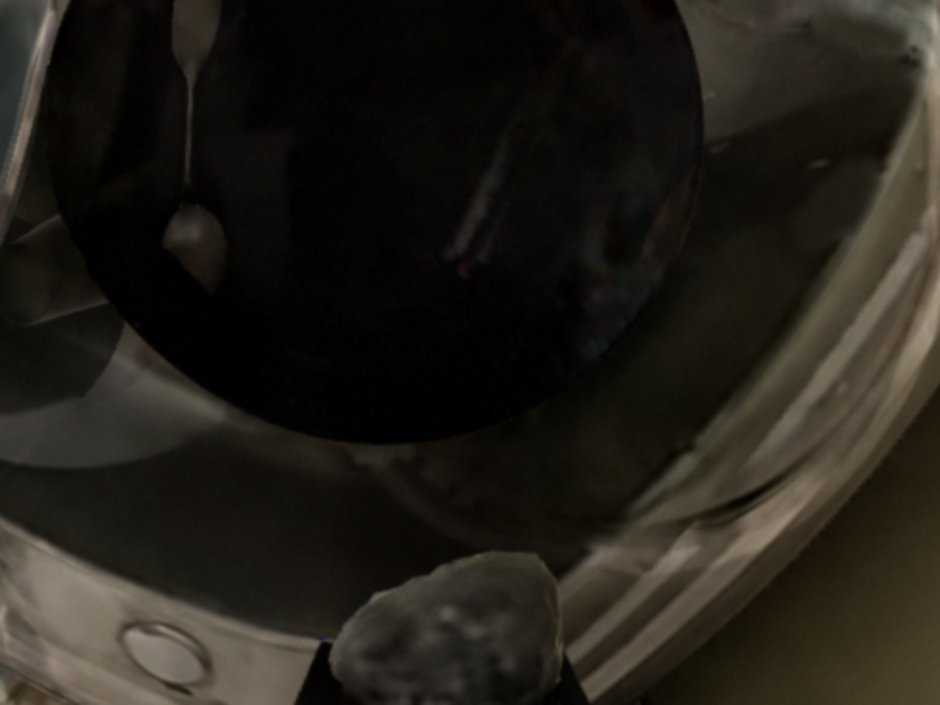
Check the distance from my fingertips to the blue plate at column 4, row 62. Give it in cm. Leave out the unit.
30.0

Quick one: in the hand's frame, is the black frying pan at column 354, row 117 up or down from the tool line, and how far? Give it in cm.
15.5 up

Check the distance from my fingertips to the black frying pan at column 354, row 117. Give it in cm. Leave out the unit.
19.6

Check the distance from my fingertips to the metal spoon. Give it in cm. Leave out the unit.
23.5

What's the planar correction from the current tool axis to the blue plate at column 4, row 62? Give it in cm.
19.5 left and 20.6 up

